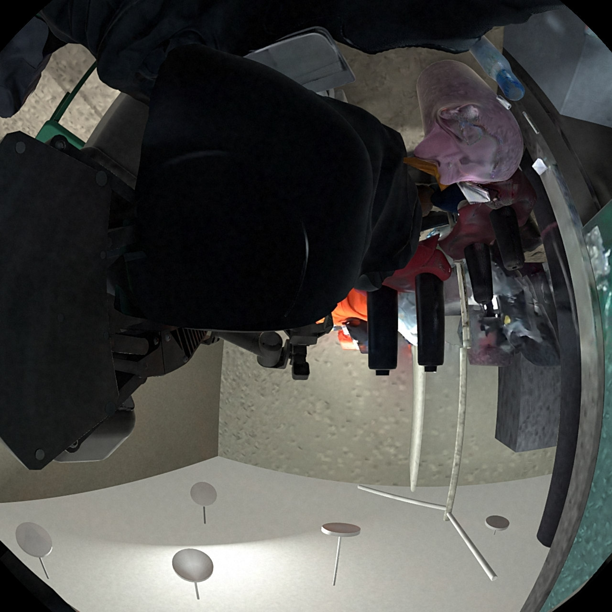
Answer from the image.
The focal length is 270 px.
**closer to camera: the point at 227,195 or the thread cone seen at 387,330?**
point at 227,195

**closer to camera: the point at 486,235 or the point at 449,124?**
point at 449,124

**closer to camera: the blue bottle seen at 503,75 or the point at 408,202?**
blue bottle seen at 503,75

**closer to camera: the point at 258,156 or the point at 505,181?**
point at 258,156

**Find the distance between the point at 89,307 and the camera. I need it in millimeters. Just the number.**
61

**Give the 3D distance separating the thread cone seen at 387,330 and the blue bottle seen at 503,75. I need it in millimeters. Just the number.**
558

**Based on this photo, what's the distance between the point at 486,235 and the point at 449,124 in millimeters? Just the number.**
282

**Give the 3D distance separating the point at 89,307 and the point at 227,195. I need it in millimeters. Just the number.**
71

